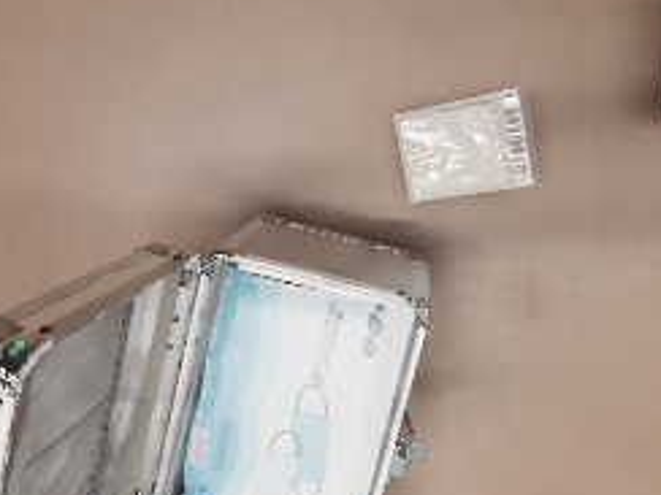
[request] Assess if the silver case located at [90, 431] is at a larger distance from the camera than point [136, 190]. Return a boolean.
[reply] false
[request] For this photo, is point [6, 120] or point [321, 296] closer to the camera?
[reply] point [321, 296]
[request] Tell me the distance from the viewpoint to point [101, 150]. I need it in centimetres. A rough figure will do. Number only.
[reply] 55
